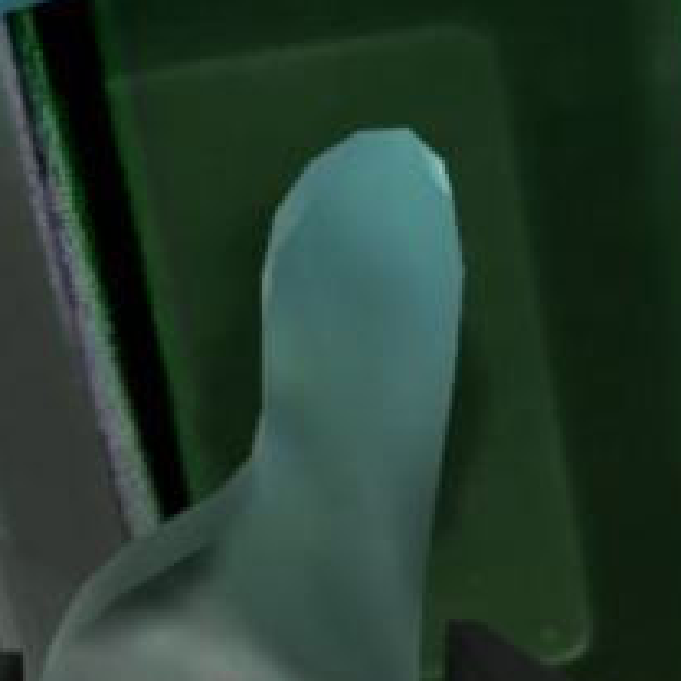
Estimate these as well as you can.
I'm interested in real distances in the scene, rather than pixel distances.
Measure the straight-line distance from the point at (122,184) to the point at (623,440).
3.5 inches
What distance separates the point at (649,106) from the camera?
9.1 inches
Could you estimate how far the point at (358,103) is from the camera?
9.0 inches
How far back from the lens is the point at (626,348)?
10.0 inches
